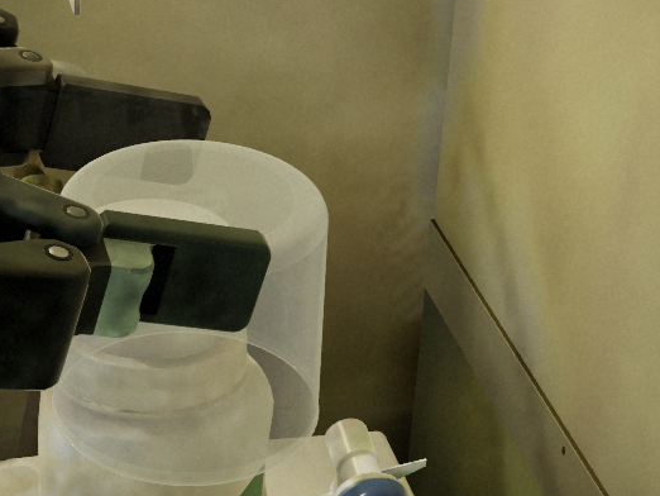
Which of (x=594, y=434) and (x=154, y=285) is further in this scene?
(x=594, y=434)

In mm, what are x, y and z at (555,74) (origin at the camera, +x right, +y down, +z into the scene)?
(124, -95, 1026)

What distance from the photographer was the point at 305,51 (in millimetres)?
1185

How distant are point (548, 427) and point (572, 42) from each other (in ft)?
0.714

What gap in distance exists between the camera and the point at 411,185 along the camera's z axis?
4.089ft

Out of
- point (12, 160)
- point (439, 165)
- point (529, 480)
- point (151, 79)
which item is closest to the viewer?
point (12, 160)

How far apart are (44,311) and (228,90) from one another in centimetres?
83.8

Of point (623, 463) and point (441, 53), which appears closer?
point (623, 463)

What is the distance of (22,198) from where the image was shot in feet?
1.225

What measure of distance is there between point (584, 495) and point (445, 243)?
270mm

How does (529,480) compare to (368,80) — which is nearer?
(529,480)

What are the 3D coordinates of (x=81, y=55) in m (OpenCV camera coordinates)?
(-0.153, -0.119, 1.151)

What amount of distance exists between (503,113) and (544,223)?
0.090 m

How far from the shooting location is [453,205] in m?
1.218

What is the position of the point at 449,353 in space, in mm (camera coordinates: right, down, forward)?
(79, 70, 1236)

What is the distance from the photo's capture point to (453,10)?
3.924ft

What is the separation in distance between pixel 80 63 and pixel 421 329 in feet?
1.022

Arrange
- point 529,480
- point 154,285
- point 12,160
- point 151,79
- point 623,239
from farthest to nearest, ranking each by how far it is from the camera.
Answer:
1. point 151,79
2. point 529,480
3. point 623,239
4. point 12,160
5. point 154,285

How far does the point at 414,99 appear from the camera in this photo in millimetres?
1218

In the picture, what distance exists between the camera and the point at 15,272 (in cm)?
34.8

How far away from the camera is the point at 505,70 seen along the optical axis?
3.631ft

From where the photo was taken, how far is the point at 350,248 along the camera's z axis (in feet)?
4.125

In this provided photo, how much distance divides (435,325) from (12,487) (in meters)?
0.451
